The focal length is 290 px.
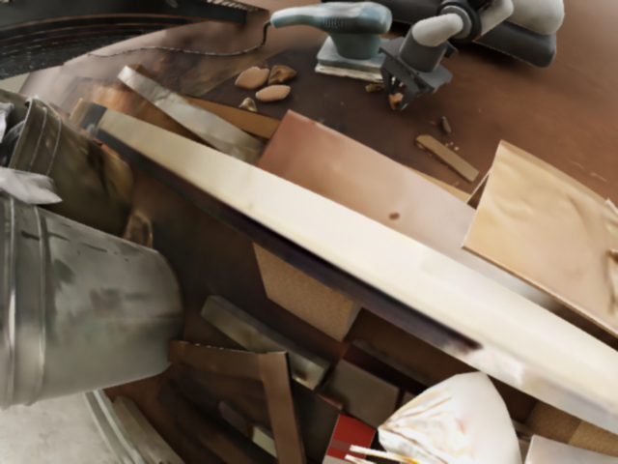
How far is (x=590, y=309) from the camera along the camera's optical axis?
0.397ft

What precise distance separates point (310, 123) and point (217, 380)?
431 millimetres

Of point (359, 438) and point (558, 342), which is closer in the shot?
point (558, 342)

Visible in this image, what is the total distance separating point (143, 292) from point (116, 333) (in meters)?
0.09

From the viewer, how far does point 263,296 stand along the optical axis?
0.45 meters

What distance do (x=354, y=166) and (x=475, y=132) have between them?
259 millimetres

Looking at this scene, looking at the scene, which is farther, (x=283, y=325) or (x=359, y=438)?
(x=283, y=325)

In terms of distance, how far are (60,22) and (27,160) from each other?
32.3 centimetres

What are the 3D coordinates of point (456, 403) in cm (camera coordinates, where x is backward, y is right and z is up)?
(-23.2, 15.0, -17.5)

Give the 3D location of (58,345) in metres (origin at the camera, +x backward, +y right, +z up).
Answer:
(-0.231, -0.295, -0.133)

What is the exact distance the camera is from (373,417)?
30.1 centimetres

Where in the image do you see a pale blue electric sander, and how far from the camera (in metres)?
(361, 30), 0.383 metres

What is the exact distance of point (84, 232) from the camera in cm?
34.1

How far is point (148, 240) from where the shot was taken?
552 mm

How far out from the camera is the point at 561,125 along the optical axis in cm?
35.3

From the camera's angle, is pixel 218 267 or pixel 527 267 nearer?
pixel 527 267

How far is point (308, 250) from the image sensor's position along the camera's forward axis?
0.22m

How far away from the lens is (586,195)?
0.450 feet
